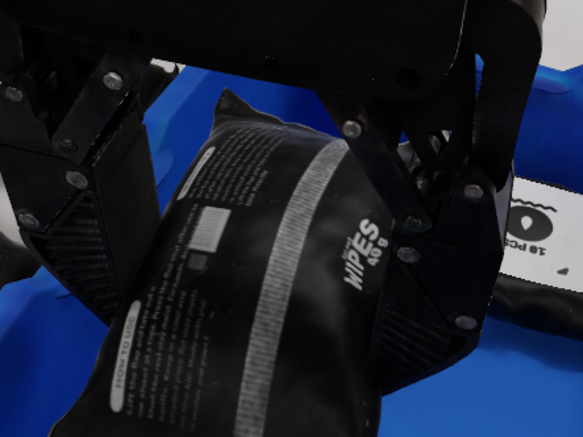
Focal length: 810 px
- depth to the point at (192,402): 204 mm
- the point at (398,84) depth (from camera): 122 mm
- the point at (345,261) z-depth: 218 mm
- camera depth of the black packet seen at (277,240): 216 mm
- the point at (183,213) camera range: 224 mm
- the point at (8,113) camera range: 174 mm
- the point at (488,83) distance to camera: 139 mm
